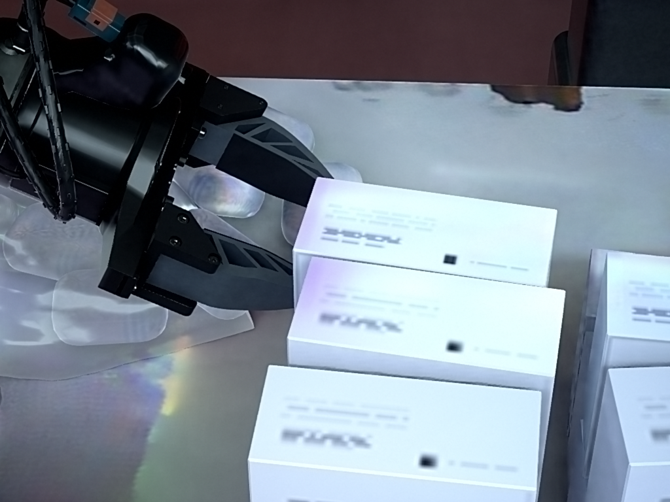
Input: Tell which is farther away: the point at x=518, y=283 or the point at x=228, y=304.
Output: point at x=228, y=304
Input: Which sits closer to the camera, the point at x=184, y=267 or the point at x=294, y=222, in this frame?
Output: point at x=184, y=267
Input: How far does the point at x=490, y=357 lie from the point of view of this shot? Give it in meters. Digits only.
Output: 0.591
Input: How far from the camera would you say the point at x=358, y=275 is? Give it in meters. Digits only.
Output: 0.623
Input: How far away does the point at x=32, y=36 sit from the point where this was shot? Give it in meters. Digits only.
Output: 0.653
